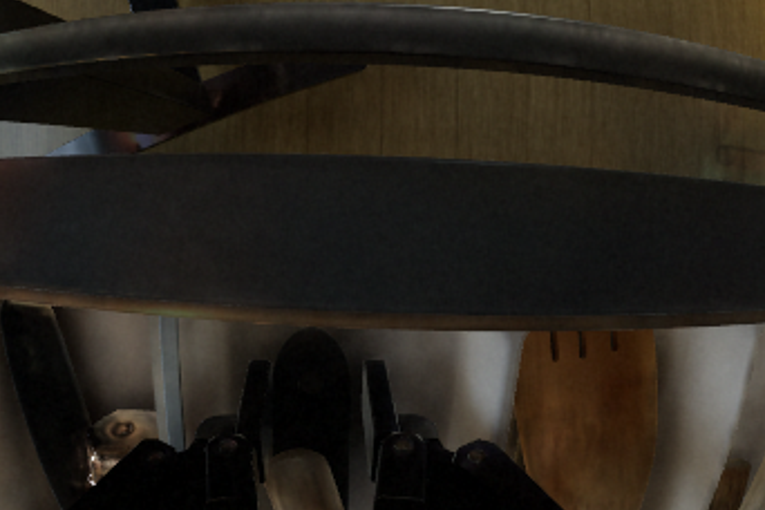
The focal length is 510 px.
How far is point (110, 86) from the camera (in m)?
0.44
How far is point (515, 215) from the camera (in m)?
0.06
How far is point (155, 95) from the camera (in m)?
0.54
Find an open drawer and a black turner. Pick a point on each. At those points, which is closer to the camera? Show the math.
Open drawer: at (544, 251), depth ≈ 5.8 cm
Black turner: at (307, 423), depth ≈ 16.2 cm
Depths: 5.8 < 16.2
Closer: open drawer
